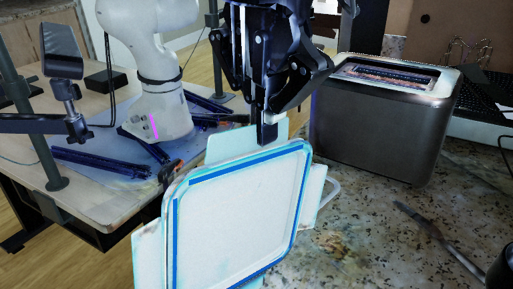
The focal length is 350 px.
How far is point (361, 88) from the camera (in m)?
0.655
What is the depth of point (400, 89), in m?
0.629
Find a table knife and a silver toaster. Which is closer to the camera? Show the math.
Table knife: pixel (482, 274), depth ≈ 52.6 cm
Silver toaster: pixel (385, 122), depth ≈ 65.5 cm
Depths: 52.6 < 65.5
Closer: table knife
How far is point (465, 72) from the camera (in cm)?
73.4
